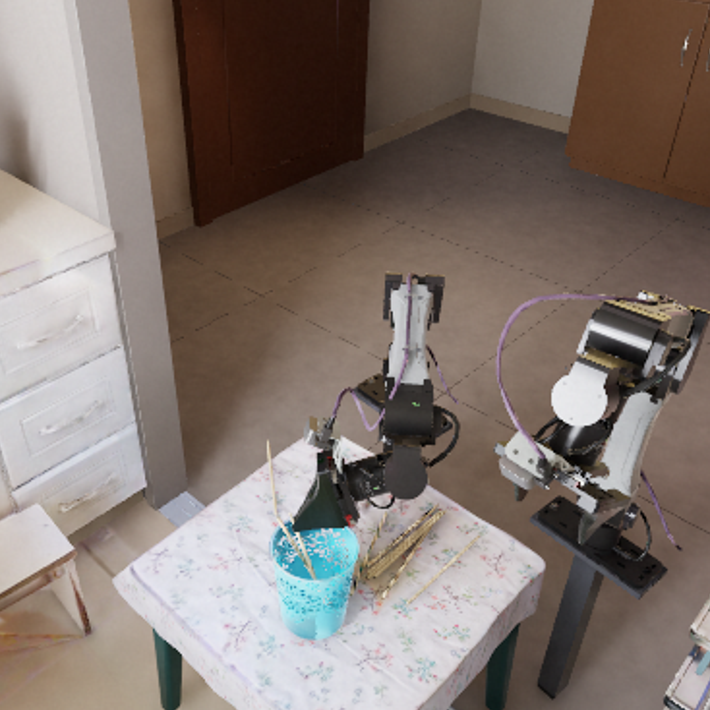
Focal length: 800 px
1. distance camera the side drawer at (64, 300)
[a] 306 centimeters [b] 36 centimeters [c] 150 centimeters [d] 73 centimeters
c
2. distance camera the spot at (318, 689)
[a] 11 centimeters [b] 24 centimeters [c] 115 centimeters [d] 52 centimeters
c
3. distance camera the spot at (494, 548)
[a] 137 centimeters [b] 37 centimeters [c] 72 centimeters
a
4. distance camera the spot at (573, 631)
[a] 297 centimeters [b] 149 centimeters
b
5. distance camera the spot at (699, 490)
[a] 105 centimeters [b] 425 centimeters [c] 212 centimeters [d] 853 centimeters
c
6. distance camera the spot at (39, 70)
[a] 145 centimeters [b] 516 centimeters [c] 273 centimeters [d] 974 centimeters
a
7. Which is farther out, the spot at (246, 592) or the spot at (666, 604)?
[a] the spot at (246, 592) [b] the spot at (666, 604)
b
